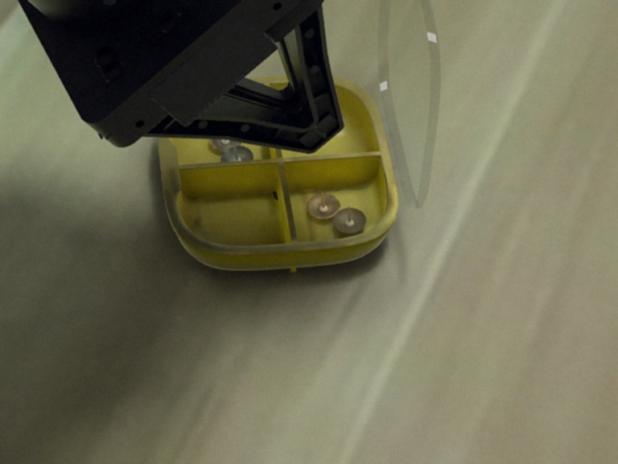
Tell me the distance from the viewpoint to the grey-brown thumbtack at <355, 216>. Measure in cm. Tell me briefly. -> About 67.6 centimetres from the camera.
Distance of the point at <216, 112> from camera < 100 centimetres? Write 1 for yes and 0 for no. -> 1
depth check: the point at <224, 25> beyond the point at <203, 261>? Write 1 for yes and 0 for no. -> 0
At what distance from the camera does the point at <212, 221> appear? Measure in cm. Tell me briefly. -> Somewhere near 67.5 centimetres.
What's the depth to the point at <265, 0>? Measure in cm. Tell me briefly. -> About 54.1 centimetres from the camera.
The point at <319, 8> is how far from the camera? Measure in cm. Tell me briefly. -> 58.9 centimetres from the camera.
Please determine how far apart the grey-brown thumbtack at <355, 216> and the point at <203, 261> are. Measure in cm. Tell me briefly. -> My estimate is 5.1 centimetres.
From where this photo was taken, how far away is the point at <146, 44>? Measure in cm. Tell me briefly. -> Around 54.9 centimetres.
